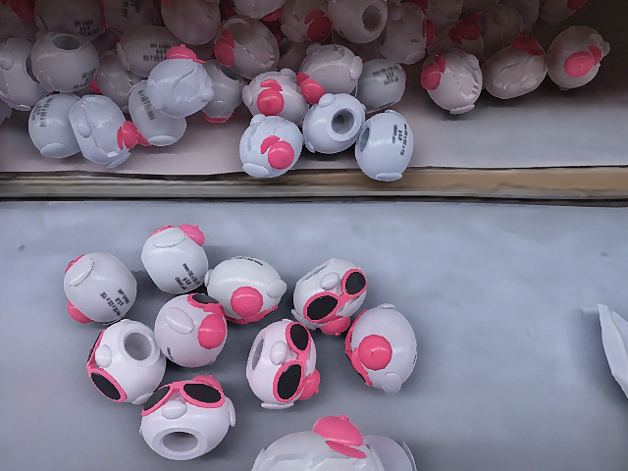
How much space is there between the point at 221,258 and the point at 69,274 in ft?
0.176

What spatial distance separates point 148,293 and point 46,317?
3.8 centimetres

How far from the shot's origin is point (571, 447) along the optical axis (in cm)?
14.8

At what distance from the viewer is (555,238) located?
0.610 feet

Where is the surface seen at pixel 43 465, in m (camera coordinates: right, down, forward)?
(-0.086, 0.073, 0.148)

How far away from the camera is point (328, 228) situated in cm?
19.0

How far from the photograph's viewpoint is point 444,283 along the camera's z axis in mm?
177

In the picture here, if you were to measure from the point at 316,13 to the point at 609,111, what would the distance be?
0.135m

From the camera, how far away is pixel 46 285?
0.180 m

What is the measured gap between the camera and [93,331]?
170mm

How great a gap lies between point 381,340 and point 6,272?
148mm

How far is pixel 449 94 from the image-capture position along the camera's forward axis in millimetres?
191

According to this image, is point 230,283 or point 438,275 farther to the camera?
point 438,275

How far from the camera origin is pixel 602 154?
0.631 feet

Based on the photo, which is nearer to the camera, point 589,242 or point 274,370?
point 274,370

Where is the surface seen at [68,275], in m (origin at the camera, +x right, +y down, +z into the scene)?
(-0.081, 0.013, 0.154)

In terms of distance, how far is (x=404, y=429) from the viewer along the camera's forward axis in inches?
5.96

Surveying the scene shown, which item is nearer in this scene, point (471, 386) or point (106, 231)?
point (471, 386)

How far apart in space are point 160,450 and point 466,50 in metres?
0.191

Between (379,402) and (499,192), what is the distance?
0.095 metres

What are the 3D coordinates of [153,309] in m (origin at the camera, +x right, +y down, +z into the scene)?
(-0.060, 0.028, 0.174)
